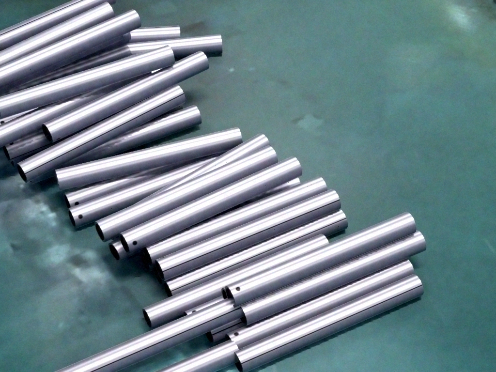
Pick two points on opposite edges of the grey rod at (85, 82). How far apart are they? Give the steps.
Actual size ~ 1.6 cm
Opposite edges: (82, 71), (88, 91)
Size in pixels = sqrt((88 - 82)**2 + (91 - 71)**2) = 21 px
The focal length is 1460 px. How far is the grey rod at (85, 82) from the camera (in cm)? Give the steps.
Depth = focal length * actual size / size in pixels = 1460 * 1.6 / 21 = 111.2 cm
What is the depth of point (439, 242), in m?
1.040
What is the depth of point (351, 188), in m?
1.081
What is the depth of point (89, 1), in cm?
114.0
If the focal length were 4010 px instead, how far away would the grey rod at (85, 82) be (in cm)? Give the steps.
Depth = focal length * actual size / size in pixels = 4010 * 1.6 / 21 = 305.5 cm
